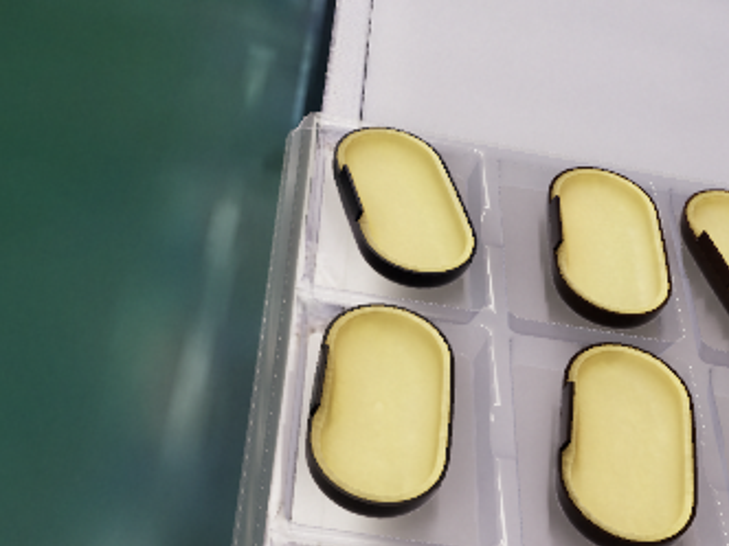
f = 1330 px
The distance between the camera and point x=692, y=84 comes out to 63.2 cm.
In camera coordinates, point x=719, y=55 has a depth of 65.6 cm.
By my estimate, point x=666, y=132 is 59.8 cm from the camera.
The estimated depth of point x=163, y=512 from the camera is 40.4 cm.
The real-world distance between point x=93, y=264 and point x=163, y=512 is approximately 10.8 cm.
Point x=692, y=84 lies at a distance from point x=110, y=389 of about 33.5 cm.
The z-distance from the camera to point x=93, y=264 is 47.4 cm.
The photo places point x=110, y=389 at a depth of 43.4 cm.
